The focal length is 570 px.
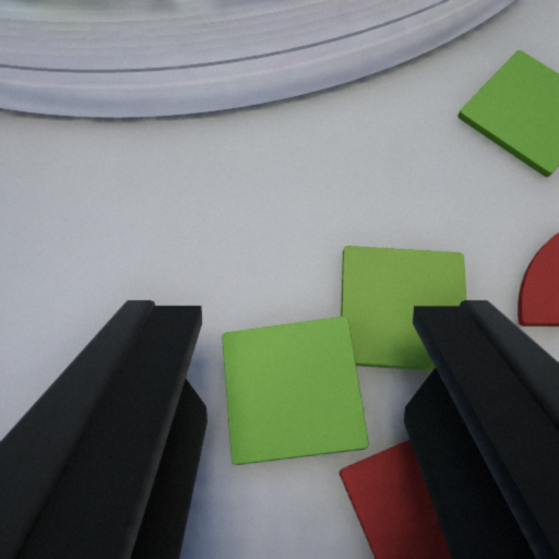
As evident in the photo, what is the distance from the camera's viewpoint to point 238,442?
0.11 meters

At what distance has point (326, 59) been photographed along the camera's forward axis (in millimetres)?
133

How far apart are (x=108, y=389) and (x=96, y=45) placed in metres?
0.08

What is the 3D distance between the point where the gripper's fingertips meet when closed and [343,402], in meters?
0.02

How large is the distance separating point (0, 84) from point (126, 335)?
0.282 feet

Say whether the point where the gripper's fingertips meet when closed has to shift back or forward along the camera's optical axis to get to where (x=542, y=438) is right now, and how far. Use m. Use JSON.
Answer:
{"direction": "back", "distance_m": 0.036}

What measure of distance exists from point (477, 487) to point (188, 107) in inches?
4.14

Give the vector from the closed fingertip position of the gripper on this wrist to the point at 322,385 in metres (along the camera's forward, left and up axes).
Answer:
(0.018, -0.004, -0.007)

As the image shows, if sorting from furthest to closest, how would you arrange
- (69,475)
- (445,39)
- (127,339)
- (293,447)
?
1. (445,39)
2. (293,447)
3. (127,339)
4. (69,475)

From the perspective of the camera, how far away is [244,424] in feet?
0.36

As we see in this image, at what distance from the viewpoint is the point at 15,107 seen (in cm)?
13.8

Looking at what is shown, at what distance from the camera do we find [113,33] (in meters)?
0.12

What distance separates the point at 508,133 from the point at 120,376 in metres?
0.11

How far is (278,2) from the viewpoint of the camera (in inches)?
4.65

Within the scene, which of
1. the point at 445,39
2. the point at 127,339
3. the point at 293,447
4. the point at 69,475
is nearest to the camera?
the point at 69,475

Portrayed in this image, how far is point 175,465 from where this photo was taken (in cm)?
7.7

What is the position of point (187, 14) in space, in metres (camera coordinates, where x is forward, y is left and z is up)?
(0.117, 0.019, 0.054)

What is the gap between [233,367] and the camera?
0.12 m

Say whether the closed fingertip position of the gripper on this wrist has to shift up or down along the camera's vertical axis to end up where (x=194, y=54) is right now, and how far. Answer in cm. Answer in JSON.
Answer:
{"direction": "up", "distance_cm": 6.3}

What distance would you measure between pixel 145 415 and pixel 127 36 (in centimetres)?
8.7

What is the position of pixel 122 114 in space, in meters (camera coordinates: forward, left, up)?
(0.138, 0.038, 0.040)

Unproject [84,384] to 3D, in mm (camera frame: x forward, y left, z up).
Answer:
(66, 22, -12)

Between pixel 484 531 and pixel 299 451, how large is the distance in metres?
0.05

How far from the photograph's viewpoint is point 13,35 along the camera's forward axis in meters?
0.12

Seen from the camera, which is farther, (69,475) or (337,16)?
(337,16)

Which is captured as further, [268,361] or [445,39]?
[445,39]

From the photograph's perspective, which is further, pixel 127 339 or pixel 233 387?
pixel 233 387
